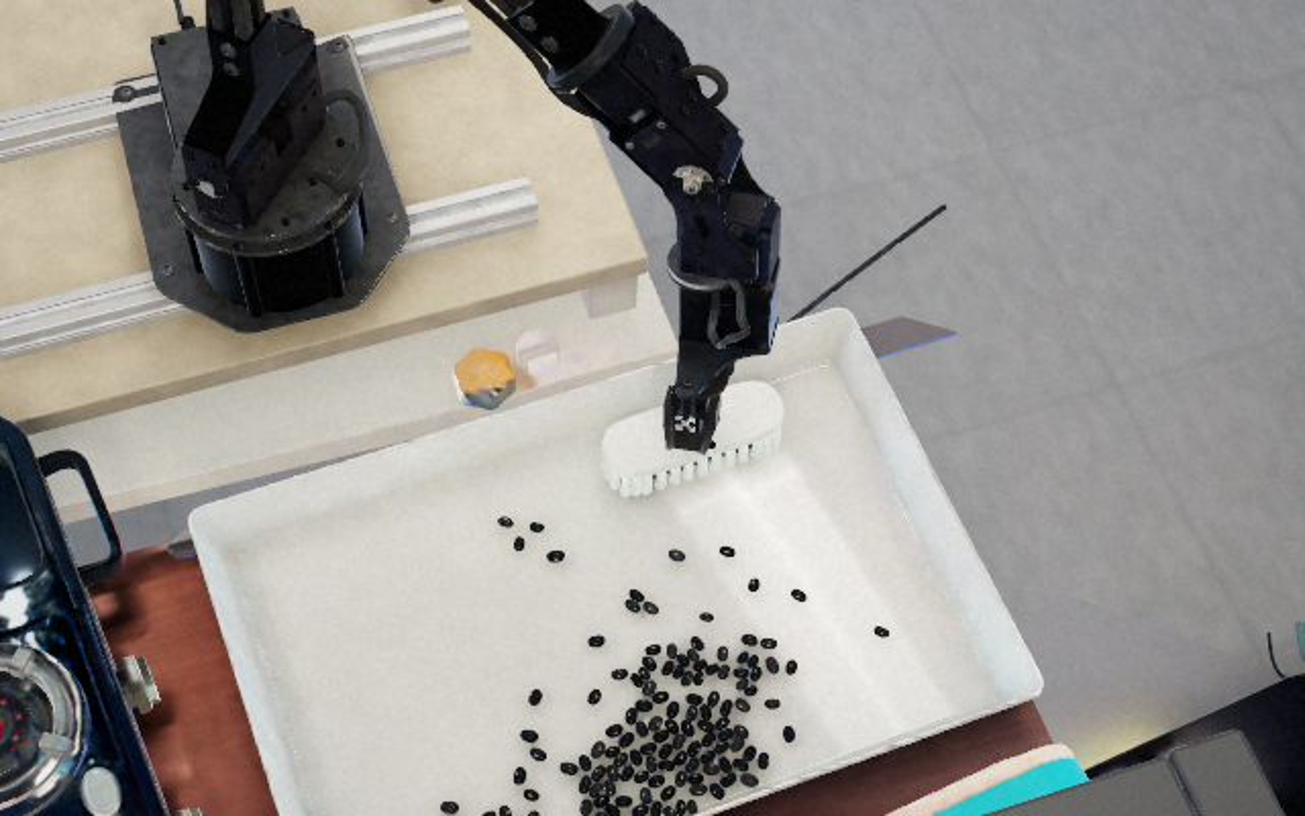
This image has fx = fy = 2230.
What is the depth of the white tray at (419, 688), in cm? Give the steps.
Actual size ≈ 38.5 cm
Opposite edges: (250, 724), (951, 505)
Apparent size = sqrt((951 - 250)^2 + (724 - 505)^2) = 734 px
Distance from the camera = focal length * actual size / apparent size = 2230 * 38.5 / 734 = 117.0 cm
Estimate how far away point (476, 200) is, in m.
1.302
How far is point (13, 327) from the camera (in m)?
1.242
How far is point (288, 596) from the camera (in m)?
1.176
